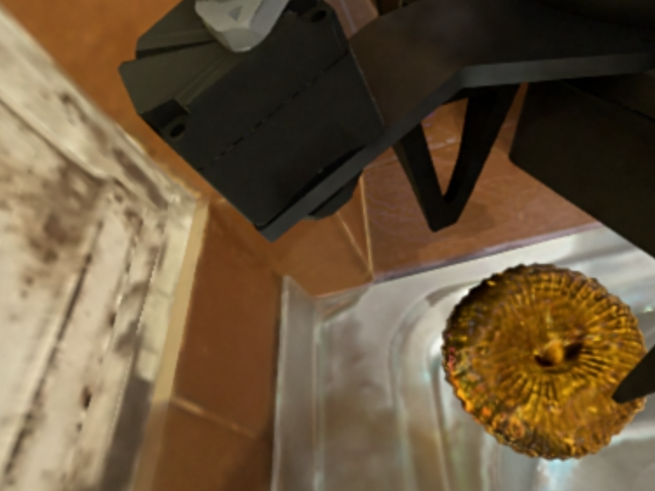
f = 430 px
viewer distance to the gold ribbed disc at 538,343	0.185 m.
3D distance between the gold ribbed disc at 538,343 and the spot at pixel 439,411	0.063 m.
camera-to-spot at pixel 610,65 distance	0.067 m.
distance camera to the spot at pixel 434,310	0.240 m.
distance the spot at pixel 434,310 to the spot at pixel 275,207	0.196 m.
the spot at pixel 275,207/the spot at pixel 477,416 farther from lens	The spot at pixel 477,416.
estimated 3D distance, the spot at pixel 549,297 to the spot at pixel 477,416	0.064 m.
viewer distance to the spot at pixel 549,297	0.186 m.
